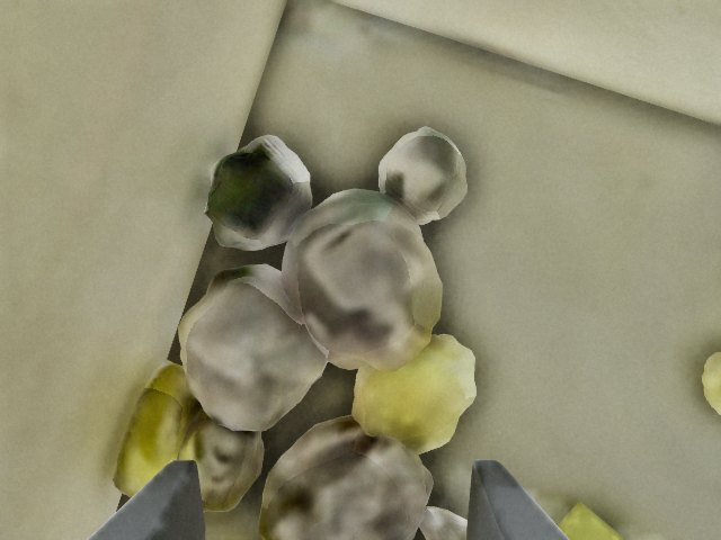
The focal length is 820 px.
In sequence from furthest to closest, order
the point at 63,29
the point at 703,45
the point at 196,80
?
the point at 196,80 > the point at 703,45 > the point at 63,29

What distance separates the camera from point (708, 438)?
0.18m

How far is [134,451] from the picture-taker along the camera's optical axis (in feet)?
0.58

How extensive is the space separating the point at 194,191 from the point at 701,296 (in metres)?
0.11

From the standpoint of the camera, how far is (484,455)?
0.19m

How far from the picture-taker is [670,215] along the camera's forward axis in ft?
0.59

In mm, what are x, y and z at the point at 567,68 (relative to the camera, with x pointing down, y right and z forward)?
(-43, 44, 175)

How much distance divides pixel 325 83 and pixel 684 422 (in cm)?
11.1

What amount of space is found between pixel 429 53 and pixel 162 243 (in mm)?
73

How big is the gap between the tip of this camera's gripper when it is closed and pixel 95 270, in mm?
64

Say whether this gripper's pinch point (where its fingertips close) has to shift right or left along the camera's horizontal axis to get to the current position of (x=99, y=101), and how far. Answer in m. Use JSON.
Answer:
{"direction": "left", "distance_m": 0.036}

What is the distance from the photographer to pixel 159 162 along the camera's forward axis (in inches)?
5.96

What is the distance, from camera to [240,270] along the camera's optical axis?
6.91 inches

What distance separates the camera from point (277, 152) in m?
0.17

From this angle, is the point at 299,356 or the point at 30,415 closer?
the point at 30,415

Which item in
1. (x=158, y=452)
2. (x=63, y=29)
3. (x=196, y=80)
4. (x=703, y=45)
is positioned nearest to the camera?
(x=63, y=29)

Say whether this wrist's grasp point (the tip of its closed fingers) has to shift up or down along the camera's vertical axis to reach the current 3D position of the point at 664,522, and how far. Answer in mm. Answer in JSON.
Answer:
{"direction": "down", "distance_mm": 28}

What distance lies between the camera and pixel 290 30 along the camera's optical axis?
0.19 m

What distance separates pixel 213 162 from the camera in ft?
0.59

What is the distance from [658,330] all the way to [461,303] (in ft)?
0.14

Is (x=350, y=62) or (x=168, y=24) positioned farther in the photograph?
(x=350, y=62)

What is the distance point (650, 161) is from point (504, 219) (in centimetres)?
3.4

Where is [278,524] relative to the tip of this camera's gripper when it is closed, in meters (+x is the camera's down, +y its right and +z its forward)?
(0.025, -0.014, 0.070)

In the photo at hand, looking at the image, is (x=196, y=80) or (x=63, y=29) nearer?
(x=63, y=29)

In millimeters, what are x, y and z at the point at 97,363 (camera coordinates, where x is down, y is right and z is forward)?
(18, -50, 156)

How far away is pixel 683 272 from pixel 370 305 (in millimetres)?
72

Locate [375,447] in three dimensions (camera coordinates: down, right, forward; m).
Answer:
(0.037, 0.003, 0.172)
